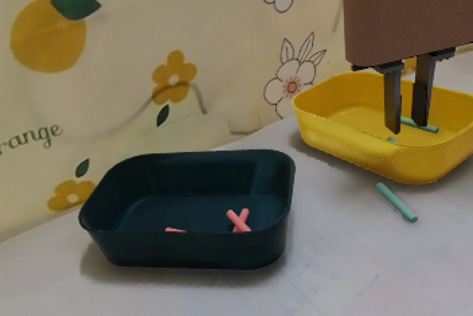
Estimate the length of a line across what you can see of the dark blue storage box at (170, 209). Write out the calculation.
Actual size ≈ 25.3 cm
Endpoints: (80, 209), (290, 209)
Size in the image = 290 - 80 = 210 px
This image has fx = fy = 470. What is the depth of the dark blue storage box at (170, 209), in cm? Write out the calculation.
Distance from the camera = focal length · actual size / size in the image = 470 · 25.3 / 210 = 56.6 cm
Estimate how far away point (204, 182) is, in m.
0.630
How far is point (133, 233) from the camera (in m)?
0.493
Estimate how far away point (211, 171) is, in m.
0.621
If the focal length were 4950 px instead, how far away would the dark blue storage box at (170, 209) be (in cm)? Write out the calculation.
Distance from the camera = focal length · actual size / size in the image = 4950 · 25.3 / 210 = 596.4 cm
